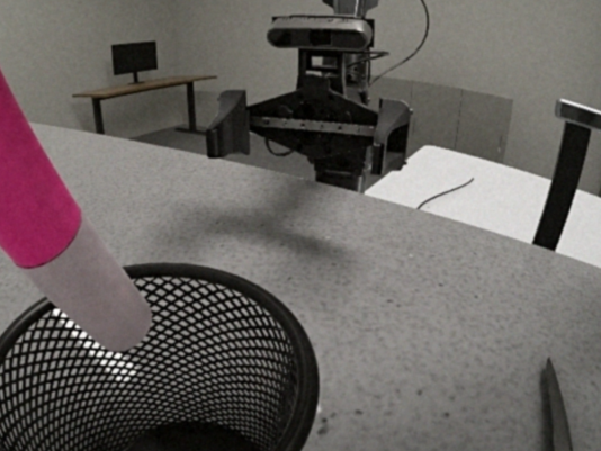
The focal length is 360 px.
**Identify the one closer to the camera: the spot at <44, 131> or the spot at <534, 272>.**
Looks like the spot at <534, 272>.

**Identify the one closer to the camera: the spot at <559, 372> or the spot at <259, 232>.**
Looks like the spot at <559, 372>.

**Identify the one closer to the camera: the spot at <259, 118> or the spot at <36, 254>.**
Looks like the spot at <36, 254>.

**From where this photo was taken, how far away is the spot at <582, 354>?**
204 mm or so.

